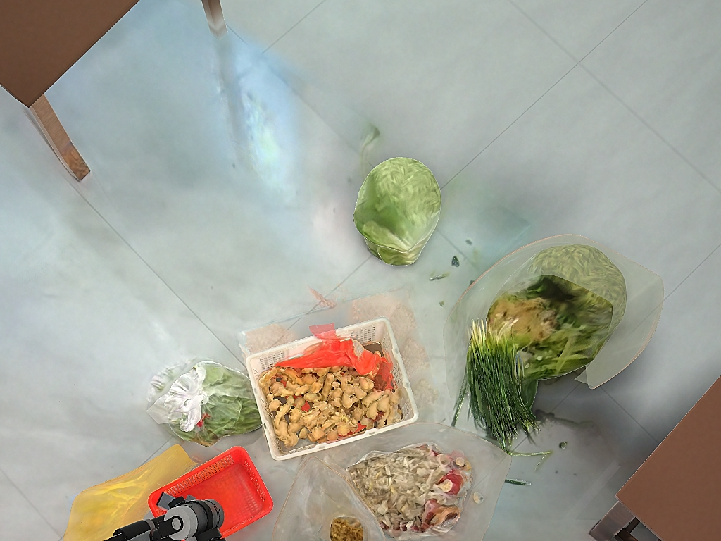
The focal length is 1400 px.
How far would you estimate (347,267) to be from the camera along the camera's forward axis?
470.7 centimetres

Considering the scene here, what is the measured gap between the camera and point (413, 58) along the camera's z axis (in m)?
4.94

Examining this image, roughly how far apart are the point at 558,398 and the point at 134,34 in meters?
1.95

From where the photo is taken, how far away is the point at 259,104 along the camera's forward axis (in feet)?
16.01

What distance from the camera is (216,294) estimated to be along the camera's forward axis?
15.335ft

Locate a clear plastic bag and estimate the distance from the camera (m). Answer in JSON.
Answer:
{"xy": [643, 301], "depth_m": 4.566}

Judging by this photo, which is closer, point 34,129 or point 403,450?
point 403,450

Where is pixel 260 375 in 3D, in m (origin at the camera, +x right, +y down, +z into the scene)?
(-0.327, 0.343, 4.564)

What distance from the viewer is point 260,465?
450.5 cm

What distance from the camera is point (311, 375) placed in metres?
4.54

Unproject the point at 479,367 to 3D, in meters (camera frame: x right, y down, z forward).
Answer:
(0.382, 0.312, 4.519)

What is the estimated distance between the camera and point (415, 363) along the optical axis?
4.61 metres

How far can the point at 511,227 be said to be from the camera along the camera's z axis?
15.598 ft

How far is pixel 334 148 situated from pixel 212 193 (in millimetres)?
448

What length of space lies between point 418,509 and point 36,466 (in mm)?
1232

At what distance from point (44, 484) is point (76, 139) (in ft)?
3.91

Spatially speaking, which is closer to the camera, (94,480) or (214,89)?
(94,480)
